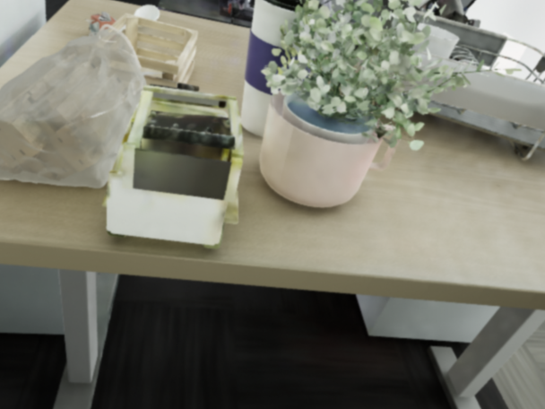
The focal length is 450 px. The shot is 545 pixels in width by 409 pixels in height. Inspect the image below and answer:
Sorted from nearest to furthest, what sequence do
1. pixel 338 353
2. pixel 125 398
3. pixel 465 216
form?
1. pixel 465 216
2. pixel 125 398
3. pixel 338 353

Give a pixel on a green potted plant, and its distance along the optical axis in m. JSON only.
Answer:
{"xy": [326, 115], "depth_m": 0.478}

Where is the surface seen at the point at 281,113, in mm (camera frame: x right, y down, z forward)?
(10, -104, 519)

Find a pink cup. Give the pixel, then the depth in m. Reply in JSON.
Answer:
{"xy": [283, 163], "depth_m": 0.459}

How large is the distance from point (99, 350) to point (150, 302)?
0.698 ft

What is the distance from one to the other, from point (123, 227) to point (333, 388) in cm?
100.8

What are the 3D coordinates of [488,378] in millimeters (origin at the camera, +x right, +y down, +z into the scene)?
(582, 467, 1190)

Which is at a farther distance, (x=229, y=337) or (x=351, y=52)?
(x=229, y=337)

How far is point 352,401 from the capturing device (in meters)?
1.178

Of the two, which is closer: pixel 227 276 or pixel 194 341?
pixel 227 276

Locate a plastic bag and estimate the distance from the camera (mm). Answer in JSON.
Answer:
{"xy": [90, 77], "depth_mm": 410}

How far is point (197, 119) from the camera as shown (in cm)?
36.8

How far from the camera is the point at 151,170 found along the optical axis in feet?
1.074

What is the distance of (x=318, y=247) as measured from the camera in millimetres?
437

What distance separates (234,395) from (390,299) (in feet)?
1.631

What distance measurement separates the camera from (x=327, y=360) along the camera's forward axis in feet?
4.156

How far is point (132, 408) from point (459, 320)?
951 millimetres

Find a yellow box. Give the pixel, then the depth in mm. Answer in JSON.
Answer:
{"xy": [160, 167], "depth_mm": 326}

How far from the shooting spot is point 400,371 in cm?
129.2

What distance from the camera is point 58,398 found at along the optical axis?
98.7cm

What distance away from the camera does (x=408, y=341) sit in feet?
4.575
